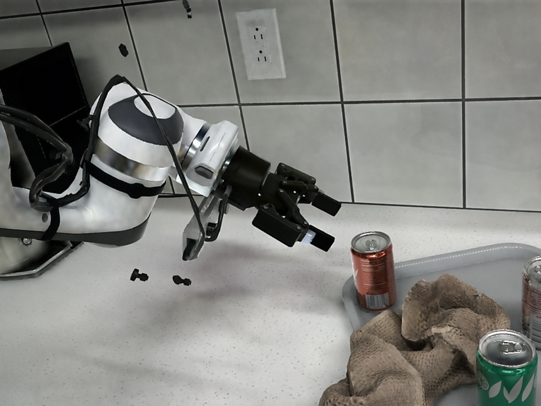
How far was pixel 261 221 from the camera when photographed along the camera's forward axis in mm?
719

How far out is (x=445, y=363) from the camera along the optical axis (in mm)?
662

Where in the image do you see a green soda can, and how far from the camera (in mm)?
(516,380), 566 mm

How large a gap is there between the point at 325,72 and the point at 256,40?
0.437 ft

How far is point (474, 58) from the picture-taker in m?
0.905

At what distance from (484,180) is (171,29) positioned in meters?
0.620

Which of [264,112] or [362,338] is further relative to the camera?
[264,112]

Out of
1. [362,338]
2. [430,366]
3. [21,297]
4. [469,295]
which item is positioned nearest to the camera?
[430,366]

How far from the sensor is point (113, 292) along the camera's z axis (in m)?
0.986

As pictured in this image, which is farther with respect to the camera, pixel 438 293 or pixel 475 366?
pixel 438 293

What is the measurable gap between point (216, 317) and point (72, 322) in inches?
9.43

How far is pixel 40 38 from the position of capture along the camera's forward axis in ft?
3.964

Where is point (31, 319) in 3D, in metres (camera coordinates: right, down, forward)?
(-0.390, 0.189, 0.957)

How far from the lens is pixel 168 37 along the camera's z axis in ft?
3.584

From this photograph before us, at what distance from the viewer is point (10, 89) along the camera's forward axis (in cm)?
97.8

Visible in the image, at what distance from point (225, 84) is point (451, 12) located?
42.1 centimetres

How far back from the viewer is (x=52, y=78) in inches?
41.46

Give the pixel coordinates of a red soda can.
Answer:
[364,245]

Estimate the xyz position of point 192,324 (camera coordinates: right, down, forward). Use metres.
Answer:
(-0.117, 0.182, 0.876)
